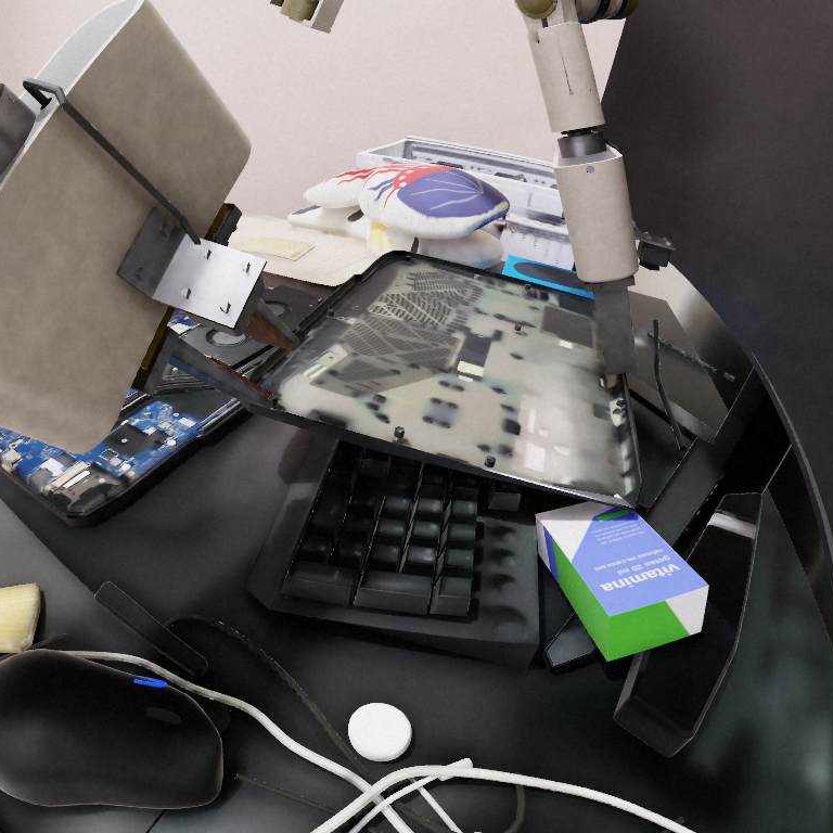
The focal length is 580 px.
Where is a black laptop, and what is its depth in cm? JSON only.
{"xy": [444, 400], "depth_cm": 38.7}
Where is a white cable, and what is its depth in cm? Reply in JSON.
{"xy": [282, 737], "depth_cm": 21.6}
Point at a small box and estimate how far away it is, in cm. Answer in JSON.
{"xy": [640, 590], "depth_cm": 25.8}
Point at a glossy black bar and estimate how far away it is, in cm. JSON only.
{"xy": [690, 671], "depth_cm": 25.0}
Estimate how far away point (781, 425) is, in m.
0.384
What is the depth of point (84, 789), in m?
0.162
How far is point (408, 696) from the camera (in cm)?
25.3
